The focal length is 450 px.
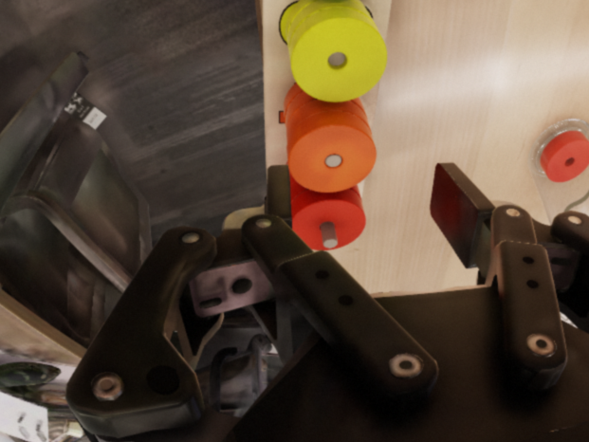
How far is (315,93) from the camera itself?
0.171 metres

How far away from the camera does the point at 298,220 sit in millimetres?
210

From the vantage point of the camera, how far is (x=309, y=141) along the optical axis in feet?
0.577

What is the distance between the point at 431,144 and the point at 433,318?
0.184 m

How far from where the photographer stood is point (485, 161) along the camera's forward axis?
265 mm

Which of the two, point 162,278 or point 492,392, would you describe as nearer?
point 492,392

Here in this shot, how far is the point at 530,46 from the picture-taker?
0.668 feet

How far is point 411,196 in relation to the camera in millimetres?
283

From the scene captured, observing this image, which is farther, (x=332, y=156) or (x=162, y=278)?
(x=332, y=156)

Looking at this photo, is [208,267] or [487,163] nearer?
[208,267]

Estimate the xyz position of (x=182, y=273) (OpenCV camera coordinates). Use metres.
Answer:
(-0.025, 0.012, 0.098)

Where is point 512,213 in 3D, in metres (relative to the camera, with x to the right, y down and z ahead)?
(0.060, -0.001, 0.115)

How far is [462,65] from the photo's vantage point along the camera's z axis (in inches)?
8.36

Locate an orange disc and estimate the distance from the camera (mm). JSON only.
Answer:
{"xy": [341, 129], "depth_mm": 172}

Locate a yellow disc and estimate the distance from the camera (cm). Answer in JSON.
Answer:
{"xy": [365, 62], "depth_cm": 16.2}

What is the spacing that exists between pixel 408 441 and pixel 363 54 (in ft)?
0.449

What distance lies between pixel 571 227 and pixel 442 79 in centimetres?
13.3

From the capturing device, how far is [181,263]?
0.099 meters
